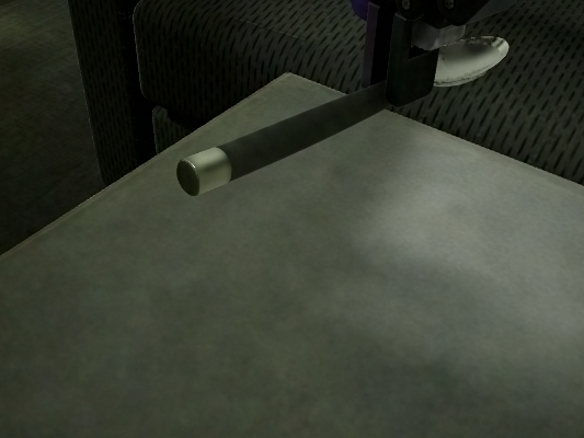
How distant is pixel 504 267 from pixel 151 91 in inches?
22.70

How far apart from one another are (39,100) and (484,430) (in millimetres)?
1289

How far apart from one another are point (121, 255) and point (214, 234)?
64mm

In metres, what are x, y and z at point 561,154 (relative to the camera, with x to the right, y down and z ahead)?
(0.250, -0.060, 0.611)

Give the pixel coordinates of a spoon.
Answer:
(324, 126)

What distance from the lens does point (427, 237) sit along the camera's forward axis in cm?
46.8

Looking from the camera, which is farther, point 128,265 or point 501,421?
point 128,265

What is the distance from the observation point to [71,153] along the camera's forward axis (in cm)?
127.3

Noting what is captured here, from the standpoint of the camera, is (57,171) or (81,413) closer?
(81,413)

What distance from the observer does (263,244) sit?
1.498ft

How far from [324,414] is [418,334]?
3.20 inches

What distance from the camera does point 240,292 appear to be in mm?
422

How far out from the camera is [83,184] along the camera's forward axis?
1.204 meters

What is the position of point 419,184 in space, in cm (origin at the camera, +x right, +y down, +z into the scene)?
(9.9, -2.7, 51.4)

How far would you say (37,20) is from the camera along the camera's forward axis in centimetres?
170.1

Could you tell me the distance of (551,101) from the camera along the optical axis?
2.093 feet

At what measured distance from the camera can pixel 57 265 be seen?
43.5cm

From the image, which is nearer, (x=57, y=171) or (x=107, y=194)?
(x=107, y=194)
